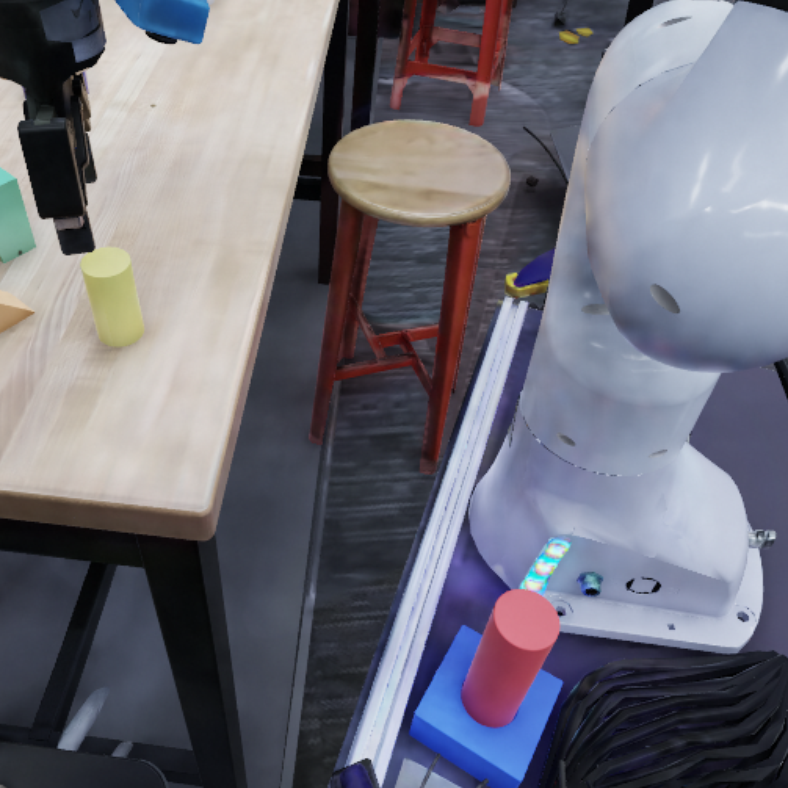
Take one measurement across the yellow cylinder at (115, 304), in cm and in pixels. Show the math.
True size ≈ 8.4 cm
Edge pixels: (101, 247), (126, 346)
Size in the image = √((126 - 101)² + (346 - 247)²) = 102 px
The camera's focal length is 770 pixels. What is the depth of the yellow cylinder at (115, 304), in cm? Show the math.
Depth = focal length · true size / size in the image = 770 · 8.4 / 102 = 63.4 cm
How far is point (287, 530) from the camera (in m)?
1.665
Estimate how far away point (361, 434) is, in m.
1.853
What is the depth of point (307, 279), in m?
2.267
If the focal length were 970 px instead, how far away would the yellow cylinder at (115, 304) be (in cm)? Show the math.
Depth = focal length · true size / size in the image = 970 · 8.4 / 102 = 79.9 cm
